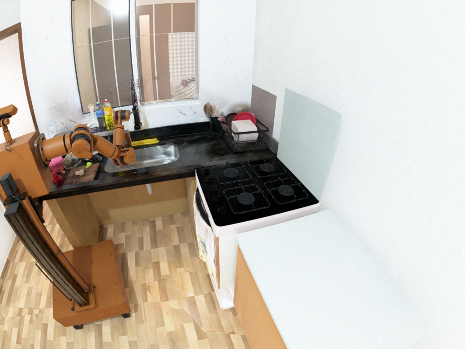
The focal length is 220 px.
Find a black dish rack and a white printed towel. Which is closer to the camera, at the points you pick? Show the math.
Black dish rack: pixel (229, 139), depth ≈ 182.0 cm
White printed towel: pixel (204, 254), depth ≈ 137.1 cm
Depths: 137.1 < 182.0
Closer to the camera: white printed towel
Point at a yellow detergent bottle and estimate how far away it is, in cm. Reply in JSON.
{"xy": [108, 106], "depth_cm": 143.9}
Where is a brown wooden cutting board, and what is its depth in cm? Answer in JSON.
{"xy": [89, 177], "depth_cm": 127.6}
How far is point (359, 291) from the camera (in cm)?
69.8
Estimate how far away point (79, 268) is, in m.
1.317
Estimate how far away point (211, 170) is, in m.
1.379
